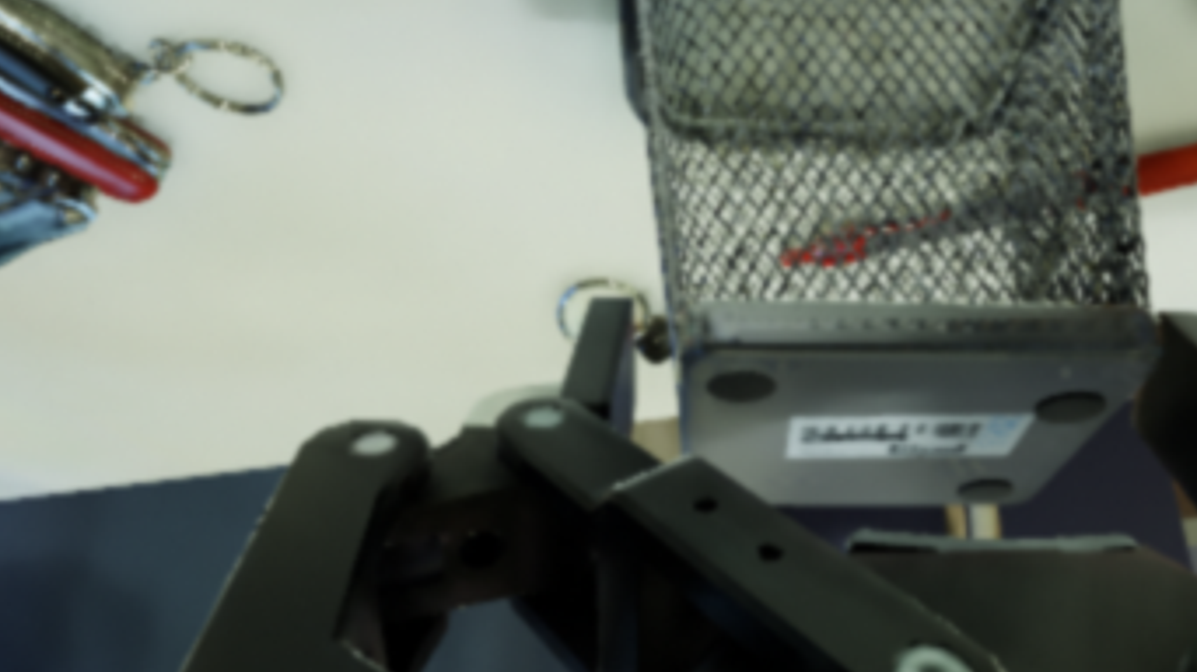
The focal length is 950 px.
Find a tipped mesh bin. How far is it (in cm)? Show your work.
Location: (848, 414)
Edge pixels: (648, 145), (1130, 116)
Size in the image = √((1130 - 648)² + (145 - 116)²) = 483 px
True size ≈ 8.1 cm
Distance = focal length × true size / size in the image = 950 × 8.1 / 483 = 15.9 cm
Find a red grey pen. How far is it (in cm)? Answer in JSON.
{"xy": [1149, 173], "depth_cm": 25.5}
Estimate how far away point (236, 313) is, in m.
0.35
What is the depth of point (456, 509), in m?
0.11
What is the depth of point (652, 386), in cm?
40.0
